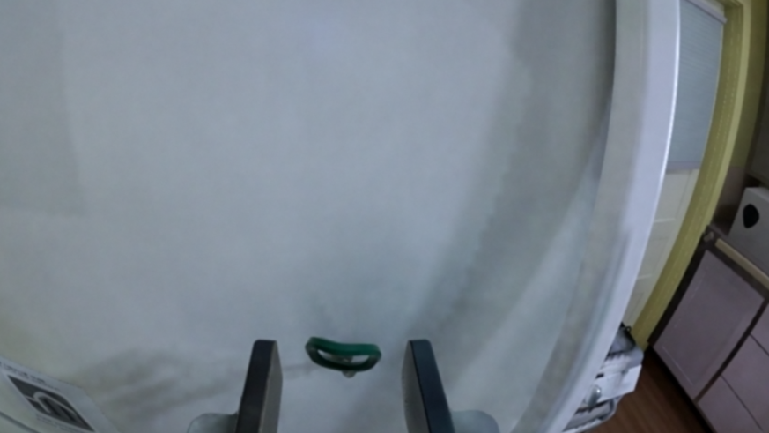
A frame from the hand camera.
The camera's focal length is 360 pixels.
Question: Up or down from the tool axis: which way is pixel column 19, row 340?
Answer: down

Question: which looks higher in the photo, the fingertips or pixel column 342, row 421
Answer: the fingertips

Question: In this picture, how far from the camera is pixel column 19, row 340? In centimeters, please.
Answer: 15.6

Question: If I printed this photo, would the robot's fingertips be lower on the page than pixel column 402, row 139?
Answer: yes

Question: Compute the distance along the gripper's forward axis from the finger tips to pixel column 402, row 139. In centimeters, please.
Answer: 2.9

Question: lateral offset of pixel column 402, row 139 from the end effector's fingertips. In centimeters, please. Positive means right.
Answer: 1.9

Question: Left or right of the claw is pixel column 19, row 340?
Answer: left

